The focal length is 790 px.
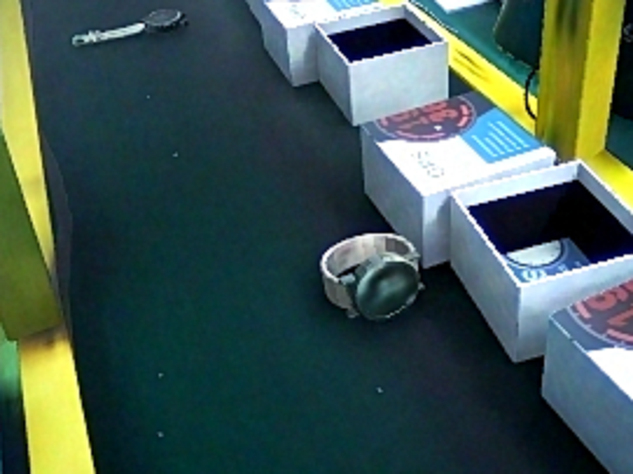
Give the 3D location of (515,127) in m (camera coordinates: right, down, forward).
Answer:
(0.141, -0.078, 0.555)

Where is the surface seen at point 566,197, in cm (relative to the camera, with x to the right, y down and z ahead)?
(16.9, -2.8, 53.4)

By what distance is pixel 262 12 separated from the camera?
79.2 centimetres

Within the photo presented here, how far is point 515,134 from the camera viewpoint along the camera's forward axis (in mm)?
548

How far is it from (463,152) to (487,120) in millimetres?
46

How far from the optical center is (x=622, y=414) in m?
0.385

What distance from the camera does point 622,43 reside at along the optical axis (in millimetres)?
618

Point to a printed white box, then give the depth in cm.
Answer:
(288, 43), 72.8 cm

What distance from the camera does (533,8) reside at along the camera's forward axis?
0.705 meters

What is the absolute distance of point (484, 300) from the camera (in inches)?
19.55

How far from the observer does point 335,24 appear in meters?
0.729

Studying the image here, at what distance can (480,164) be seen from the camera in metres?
0.525
